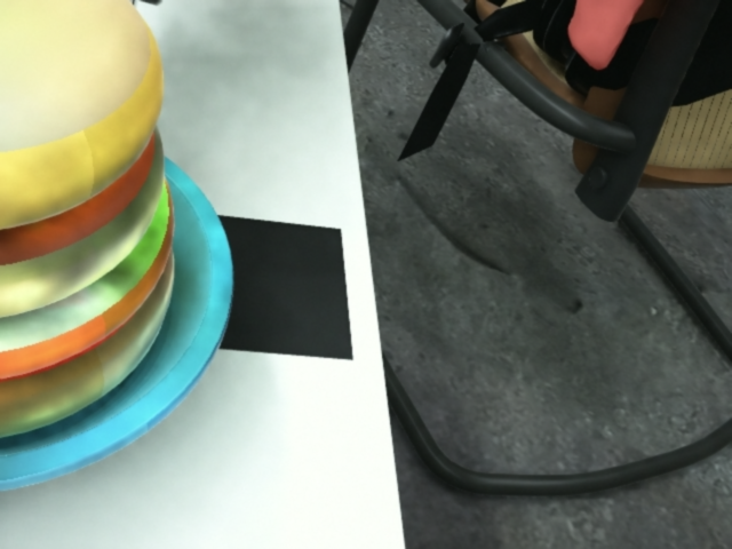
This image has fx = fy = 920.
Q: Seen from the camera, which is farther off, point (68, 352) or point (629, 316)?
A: Point (629, 316).
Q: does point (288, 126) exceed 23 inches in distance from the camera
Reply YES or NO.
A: NO.
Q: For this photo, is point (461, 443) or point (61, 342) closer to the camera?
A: Point (61, 342).
